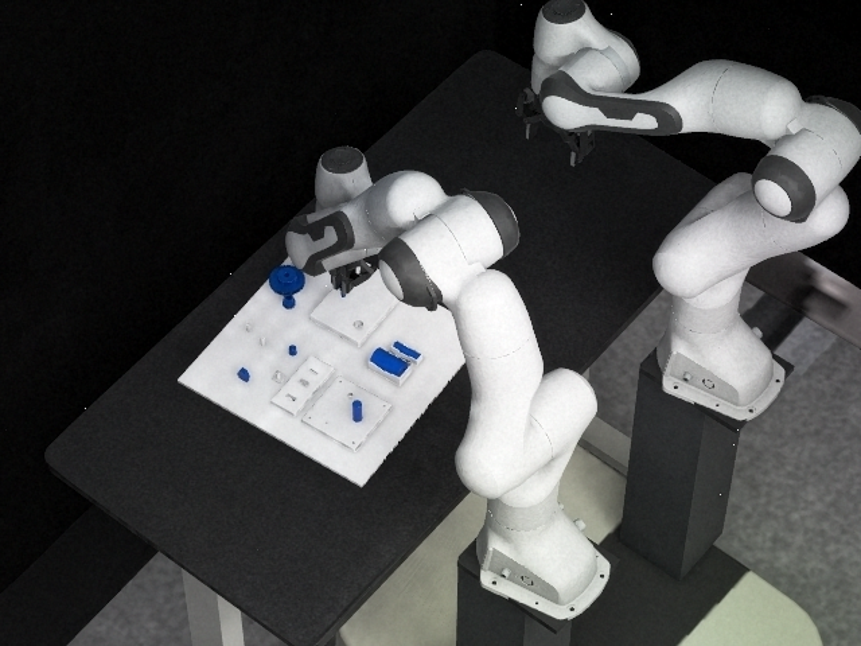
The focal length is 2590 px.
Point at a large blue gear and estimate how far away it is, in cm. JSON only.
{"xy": [287, 285], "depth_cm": 451.9}
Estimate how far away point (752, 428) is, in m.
5.417
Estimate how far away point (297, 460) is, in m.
4.319
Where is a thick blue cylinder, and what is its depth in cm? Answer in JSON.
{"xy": [384, 362], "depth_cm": 439.7}
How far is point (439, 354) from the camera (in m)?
4.444
